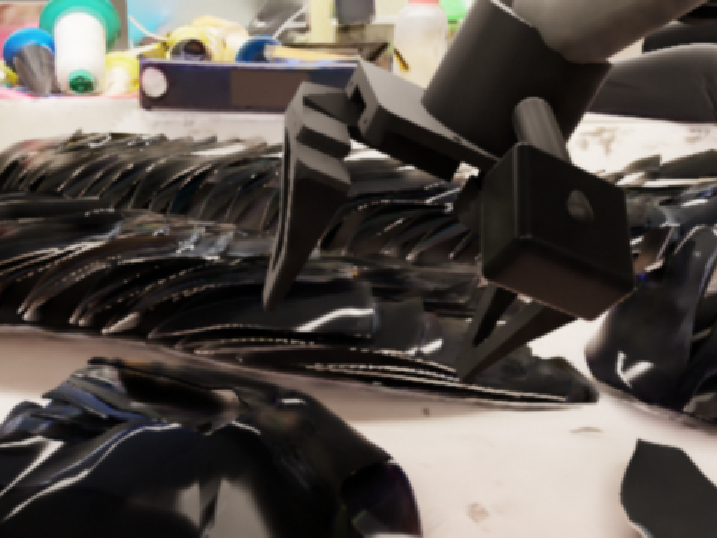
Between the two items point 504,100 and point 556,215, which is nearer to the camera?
point 556,215

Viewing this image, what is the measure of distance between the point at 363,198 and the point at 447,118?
39.8 centimetres

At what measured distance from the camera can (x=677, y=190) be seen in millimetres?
808

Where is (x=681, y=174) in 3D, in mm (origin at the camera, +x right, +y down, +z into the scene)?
(281, -82, 791)

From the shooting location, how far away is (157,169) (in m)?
0.802

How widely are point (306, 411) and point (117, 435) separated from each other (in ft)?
0.270

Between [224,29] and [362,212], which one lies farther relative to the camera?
[224,29]

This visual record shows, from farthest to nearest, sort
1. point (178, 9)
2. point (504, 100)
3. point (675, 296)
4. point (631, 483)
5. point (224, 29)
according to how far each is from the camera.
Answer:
point (178, 9) > point (224, 29) > point (675, 296) > point (631, 483) > point (504, 100)

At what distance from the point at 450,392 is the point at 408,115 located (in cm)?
25.6

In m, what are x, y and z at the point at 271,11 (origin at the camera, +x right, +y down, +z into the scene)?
(-0.130, -0.384, 1.359)

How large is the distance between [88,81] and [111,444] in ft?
2.469

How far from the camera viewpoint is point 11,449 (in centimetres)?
35.4

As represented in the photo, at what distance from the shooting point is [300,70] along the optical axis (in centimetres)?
92.1

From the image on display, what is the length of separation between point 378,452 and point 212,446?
8.6 centimetres

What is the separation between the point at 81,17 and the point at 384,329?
2.308 ft

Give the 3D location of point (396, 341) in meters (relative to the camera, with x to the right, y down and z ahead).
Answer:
(0.022, 0.042, 0.527)

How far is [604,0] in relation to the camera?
0.299 metres

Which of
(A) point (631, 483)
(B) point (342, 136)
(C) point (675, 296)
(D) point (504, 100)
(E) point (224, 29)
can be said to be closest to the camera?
(D) point (504, 100)

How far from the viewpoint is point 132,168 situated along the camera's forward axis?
805 mm

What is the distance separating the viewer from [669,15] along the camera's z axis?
303 millimetres

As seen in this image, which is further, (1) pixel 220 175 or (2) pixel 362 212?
(1) pixel 220 175

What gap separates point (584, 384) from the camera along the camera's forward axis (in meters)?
0.552

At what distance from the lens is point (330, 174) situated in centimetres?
31.7
